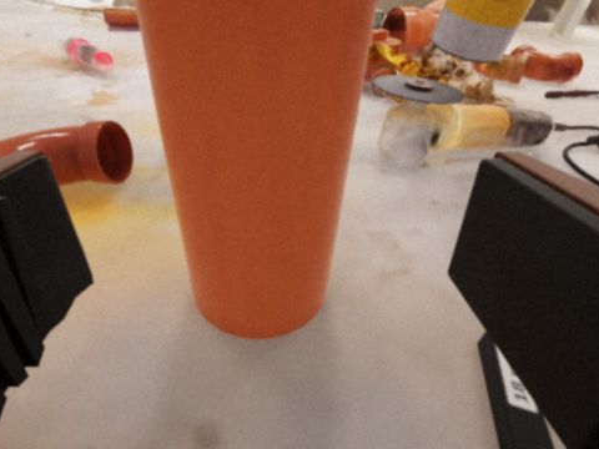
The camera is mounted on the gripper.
Camera distance of the yellow angle grinder at (x=411, y=137)? Use mm. Reply in plain English. Answer: I'd estimate 419 millimetres.
what is distance between the yellow angle grinder at (x=411, y=137) and the orange pipe segment at (x=292, y=117)
Use mm. Reply in plain English. Answer: Approximately 314 millimetres.
Compute the depth of the orange pipe segment at (x=292, y=117) in camera coordinates. Use mm. Reply in plain English. Answer: 143 millimetres, roughly.
Distance of the spot at pixel (x=539, y=301) relative to the spot at pixel (x=477, y=241)? Use mm. Reply in plain English. Answer: I get 16 millimetres.
Determine whether the spot at pixel (x=539, y=301) is located at a distance greater than 100 millimetres from the camera. Answer: no
Say how far the spot at pixel (x=204, y=54) is from the spot at pixel (x=579, y=195). Use mm. Reply in plain English. Answer: Best guess: 124 millimetres.
Estimate the distance that separates the spot at pixel (x=209, y=241) and the spot at pixel (x=240, y=275). Use mm. Reply in plain English. Answer: Somewhere around 27 millimetres.
